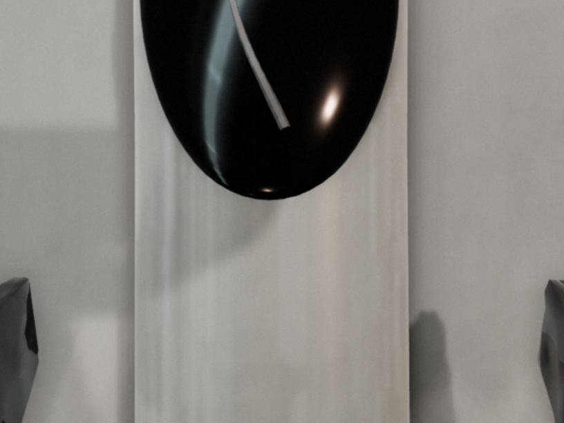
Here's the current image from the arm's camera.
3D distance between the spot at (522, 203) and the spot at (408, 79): 1.1 inches
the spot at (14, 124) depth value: 5.5 inches
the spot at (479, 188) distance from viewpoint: 5.5 inches
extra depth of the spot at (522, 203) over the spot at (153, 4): 0.9 inches
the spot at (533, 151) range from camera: 5.5 inches
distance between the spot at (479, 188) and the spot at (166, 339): 2.3 inches
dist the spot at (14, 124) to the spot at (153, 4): 1.5 inches
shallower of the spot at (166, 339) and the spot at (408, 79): The spot at (166, 339)
